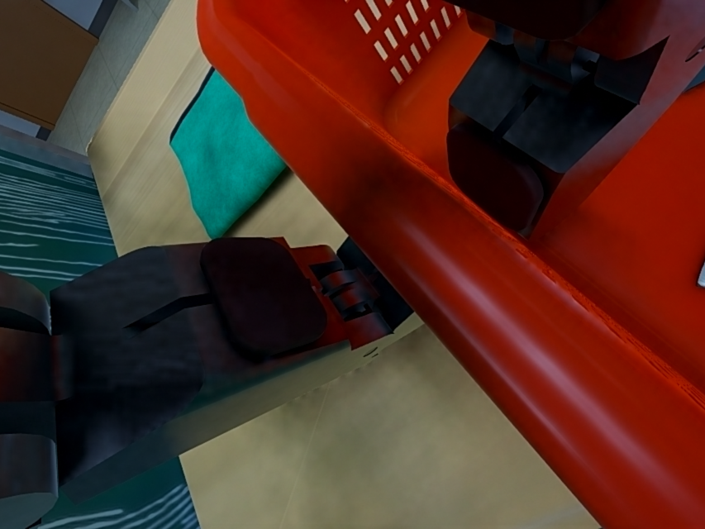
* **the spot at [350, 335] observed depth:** 2.9 inches.
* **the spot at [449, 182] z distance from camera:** 6.0 inches.
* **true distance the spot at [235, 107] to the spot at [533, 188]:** 10.9 inches.
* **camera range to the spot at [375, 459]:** 8.1 inches.
